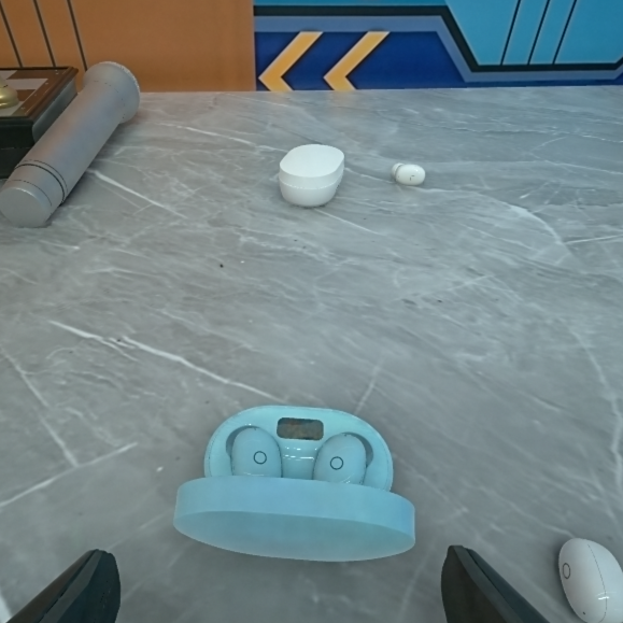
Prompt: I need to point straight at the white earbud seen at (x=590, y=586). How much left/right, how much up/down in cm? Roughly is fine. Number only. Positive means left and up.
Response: -8, -2

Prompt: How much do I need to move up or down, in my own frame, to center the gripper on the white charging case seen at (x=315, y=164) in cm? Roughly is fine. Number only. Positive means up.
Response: 8

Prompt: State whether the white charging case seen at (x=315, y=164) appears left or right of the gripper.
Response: right

